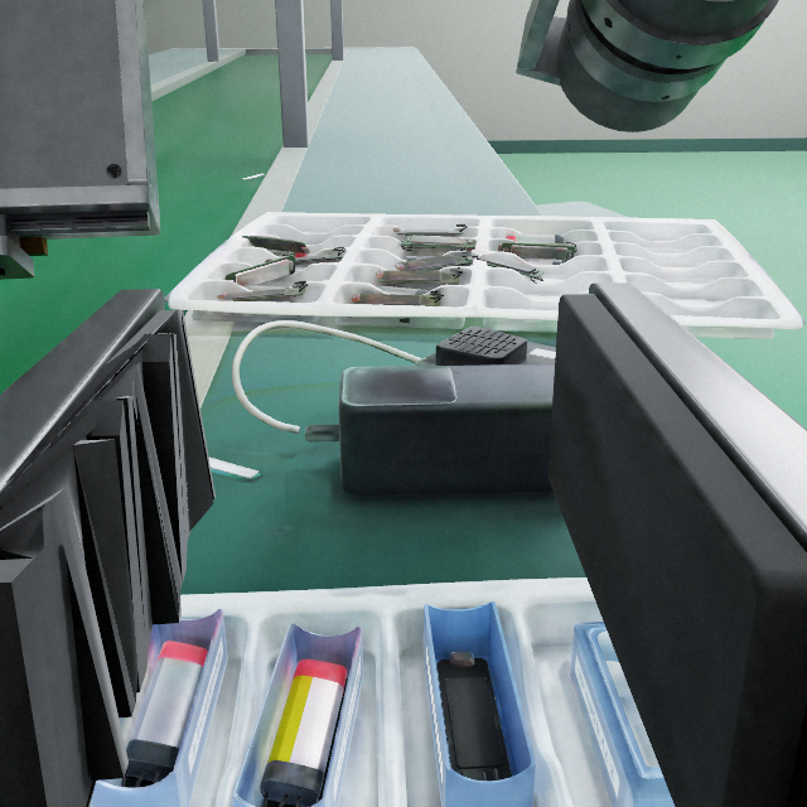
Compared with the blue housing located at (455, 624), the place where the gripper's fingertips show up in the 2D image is higher.
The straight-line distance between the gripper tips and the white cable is 40.1 cm.
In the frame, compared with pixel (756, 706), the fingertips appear higher.
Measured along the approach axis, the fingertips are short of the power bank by 32.4 cm.
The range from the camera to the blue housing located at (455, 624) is 33.9 cm.
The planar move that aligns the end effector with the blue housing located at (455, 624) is 2.8 cm to the right and 17.3 cm down.
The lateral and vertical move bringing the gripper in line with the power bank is 2.8 cm to the right and 13.9 cm down.
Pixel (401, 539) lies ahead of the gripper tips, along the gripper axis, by 28.8 cm.
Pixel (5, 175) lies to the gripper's left.
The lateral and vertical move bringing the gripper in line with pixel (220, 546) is 7.3 cm to the left and 18.9 cm down.
